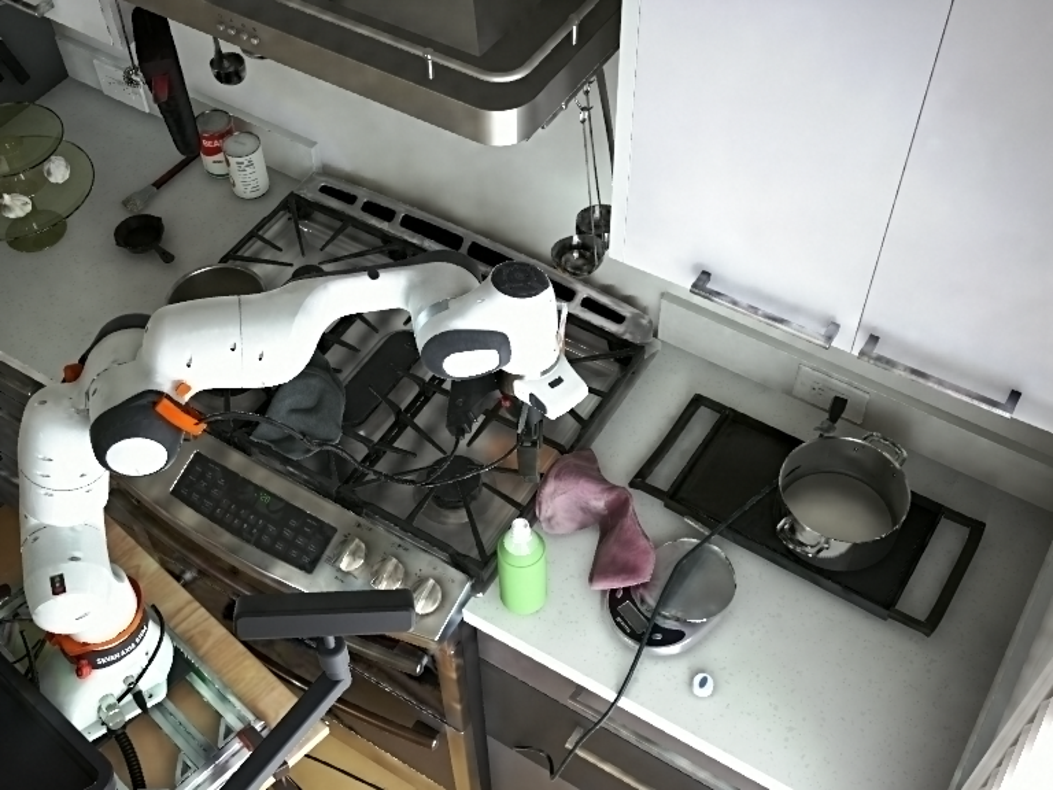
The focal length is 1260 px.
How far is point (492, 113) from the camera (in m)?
1.38
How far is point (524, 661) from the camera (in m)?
1.99
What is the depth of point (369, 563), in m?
1.94
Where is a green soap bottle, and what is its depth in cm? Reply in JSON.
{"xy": [517, 578], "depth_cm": 180.5}
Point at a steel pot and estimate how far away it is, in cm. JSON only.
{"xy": [852, 477], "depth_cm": 201.6}
